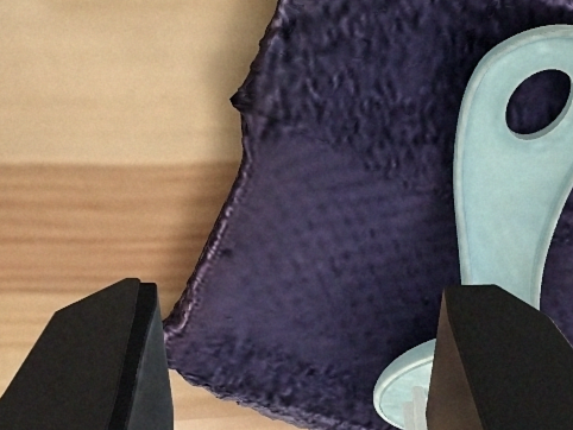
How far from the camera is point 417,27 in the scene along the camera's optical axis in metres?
0.131

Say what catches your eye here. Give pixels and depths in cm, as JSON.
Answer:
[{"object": "light blue brush", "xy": [498, 250], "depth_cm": 14.5}]

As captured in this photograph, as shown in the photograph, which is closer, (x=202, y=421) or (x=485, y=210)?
(x=485, y=210)

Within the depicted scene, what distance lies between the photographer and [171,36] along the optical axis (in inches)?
5.51

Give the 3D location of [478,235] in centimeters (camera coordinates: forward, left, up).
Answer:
(14.5, -3.8, -0.4)

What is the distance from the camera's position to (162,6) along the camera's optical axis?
0.137 metres

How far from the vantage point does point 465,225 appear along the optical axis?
0.143m

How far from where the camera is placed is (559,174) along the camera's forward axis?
0.143 meters

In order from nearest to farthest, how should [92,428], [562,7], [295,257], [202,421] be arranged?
[92,428]
[562,7]
[295,257]
[202,421]

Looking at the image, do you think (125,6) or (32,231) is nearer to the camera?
(125,6)

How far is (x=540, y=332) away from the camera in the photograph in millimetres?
81

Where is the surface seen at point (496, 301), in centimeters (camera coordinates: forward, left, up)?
(8.6, -2.5, -1.0)

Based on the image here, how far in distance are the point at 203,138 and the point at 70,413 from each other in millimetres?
87

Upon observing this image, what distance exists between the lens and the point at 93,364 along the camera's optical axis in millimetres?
76

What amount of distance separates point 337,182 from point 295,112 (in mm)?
17

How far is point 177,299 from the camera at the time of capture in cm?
16.7

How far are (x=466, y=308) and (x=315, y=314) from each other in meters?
0.077
